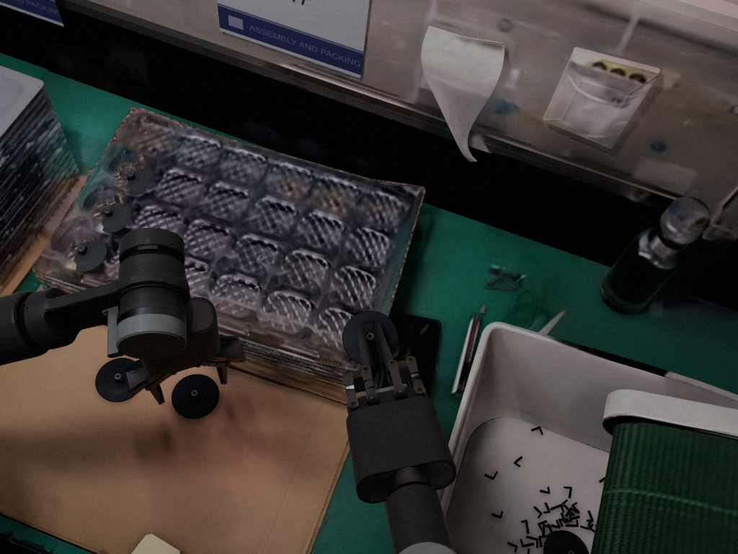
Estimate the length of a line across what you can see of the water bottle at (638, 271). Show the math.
Real size ~ 7.2 cm
Endpoints: (619, 256), (660, 288)
Size in pixels = sqrt((660 - 619)**2 + (288 - 256)**2) = 52 px
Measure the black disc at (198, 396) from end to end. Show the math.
Real size ~ 6.3 cm
Endpoints: (171, 396), (218, 396)
Size in pixels = 218 - 171 = 47 px
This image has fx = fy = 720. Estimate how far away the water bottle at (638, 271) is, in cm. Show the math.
Distance from the camera = focal length * real size / size in pixels = 720 * 7.2 / 52 = 99.7 cm
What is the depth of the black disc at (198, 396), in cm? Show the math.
Distance from the camera = focal length * real size / size in pixels = 720 * 6.3 / 47 = 96.5 cm
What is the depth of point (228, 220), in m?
1.06
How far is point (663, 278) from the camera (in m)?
1.01
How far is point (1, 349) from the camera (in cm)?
61.5
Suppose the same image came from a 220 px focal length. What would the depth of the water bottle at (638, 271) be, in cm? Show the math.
Distance from the camera = focal length * real size / size in pixels = 220 * 7.2 / 52 = 30.5 cm
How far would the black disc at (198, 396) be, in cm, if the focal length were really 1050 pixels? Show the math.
Distance from the camera = focal length * real size / size in pixels = 1050 * 6.3 / 47 = 140.7 cm
